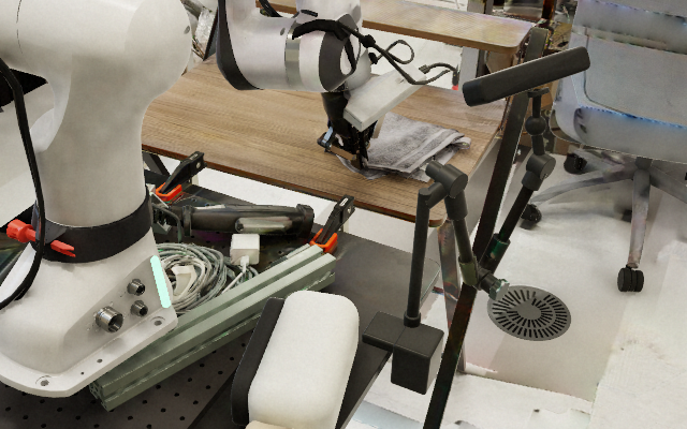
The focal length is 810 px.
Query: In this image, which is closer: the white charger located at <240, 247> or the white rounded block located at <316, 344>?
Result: The white rounded block
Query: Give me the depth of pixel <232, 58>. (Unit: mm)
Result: 1054 millimetres
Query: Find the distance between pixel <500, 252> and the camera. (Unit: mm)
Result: 1014 millimetres
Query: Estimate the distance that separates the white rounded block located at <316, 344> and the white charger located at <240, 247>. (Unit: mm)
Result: 250 millimetres
